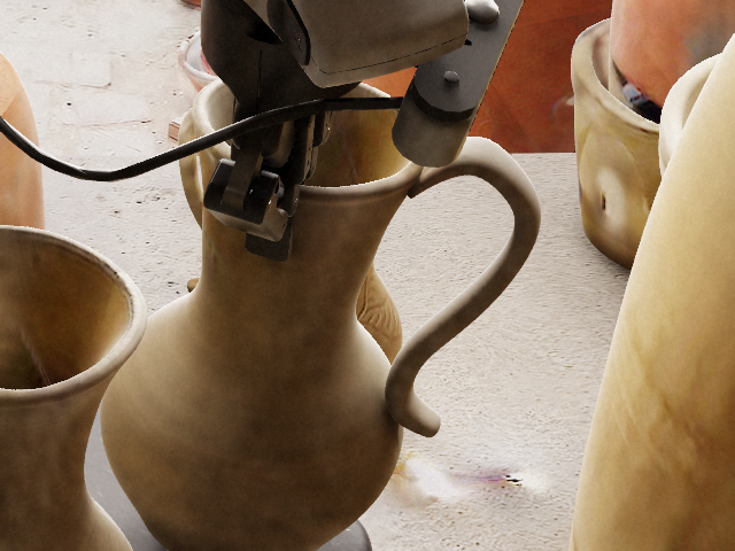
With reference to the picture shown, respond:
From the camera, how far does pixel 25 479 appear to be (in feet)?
2.64

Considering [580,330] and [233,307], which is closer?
[233,307]

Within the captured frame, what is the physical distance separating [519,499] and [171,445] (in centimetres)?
67.1

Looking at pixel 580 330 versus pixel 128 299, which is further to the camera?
pixel 580 330

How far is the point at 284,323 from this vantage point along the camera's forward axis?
3.032 feet

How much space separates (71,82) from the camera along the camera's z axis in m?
2.44

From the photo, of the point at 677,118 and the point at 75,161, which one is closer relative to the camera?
the point at 677,118

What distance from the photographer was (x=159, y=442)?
0.94m

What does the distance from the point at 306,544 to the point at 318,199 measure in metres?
0.21

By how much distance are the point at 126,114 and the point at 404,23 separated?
174.0cm

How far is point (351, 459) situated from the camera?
954mm

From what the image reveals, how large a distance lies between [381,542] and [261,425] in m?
0.58

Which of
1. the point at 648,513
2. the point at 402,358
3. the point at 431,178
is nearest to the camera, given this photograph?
the point at 431,178

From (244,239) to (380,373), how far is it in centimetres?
13.2

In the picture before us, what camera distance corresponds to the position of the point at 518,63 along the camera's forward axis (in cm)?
217.1

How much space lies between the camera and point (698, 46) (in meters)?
1.69

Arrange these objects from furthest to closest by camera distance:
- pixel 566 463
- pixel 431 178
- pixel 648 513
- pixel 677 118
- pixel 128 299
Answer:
pixel 566 463, pixel 677 118, pixel 648 513, pixel 431 178, pixel 128 299

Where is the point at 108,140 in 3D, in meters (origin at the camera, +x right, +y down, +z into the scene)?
(-0.324, -0.169, 2.340)

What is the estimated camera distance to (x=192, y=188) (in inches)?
59.07

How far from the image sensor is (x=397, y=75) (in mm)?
2246

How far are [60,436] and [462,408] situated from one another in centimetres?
88.2

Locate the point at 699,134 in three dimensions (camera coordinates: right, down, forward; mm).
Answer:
(179, -76, 1006)

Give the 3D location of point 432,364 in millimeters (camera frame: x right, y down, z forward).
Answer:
(59, 81, 1696)
